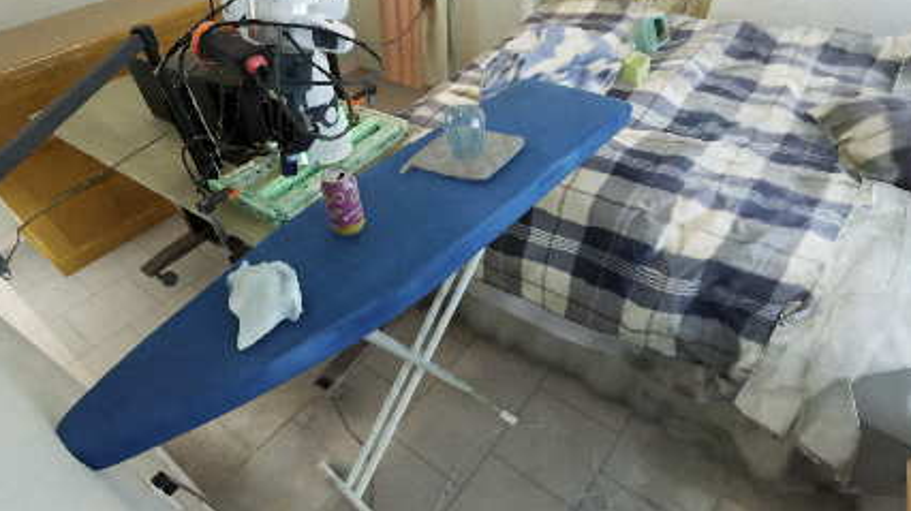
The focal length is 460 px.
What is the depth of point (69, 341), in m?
1.943
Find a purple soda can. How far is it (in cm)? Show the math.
Position in the image: (341, 195)
Opposite edges: (334, 166), (349, 234)
Apparent span = √((349 - 334)² + (234 - 166)²) = 70 px
Actual span ≈ 12.3 cm
Distance = focal length · actual span / apparent span = 460 · 12.3 / 70 = 80.8 cm
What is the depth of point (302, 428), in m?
1.611
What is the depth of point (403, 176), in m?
1.005
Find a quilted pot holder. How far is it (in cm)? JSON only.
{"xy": [480, 167], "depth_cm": 97.8}
